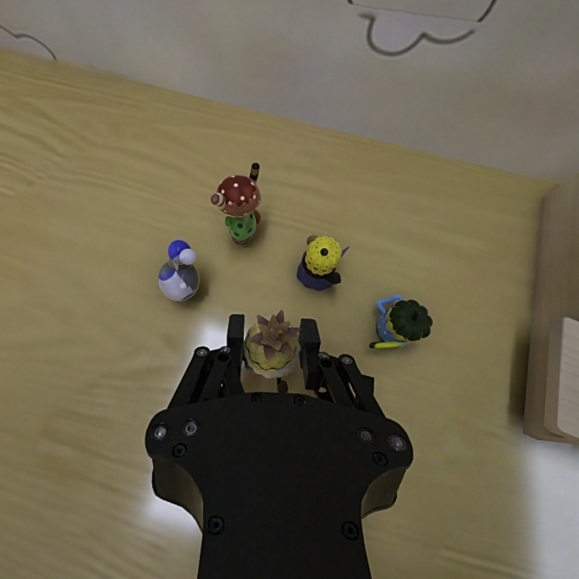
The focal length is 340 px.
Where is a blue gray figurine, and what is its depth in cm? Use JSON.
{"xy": [185, 286], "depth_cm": 21.7}
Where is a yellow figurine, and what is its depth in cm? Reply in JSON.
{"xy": [271, 347], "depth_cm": 15.0}
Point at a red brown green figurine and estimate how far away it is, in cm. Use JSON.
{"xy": [236, 200], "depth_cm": 20.8}
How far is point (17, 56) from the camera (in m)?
0.351
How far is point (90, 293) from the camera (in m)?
0.252
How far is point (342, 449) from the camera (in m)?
0.112
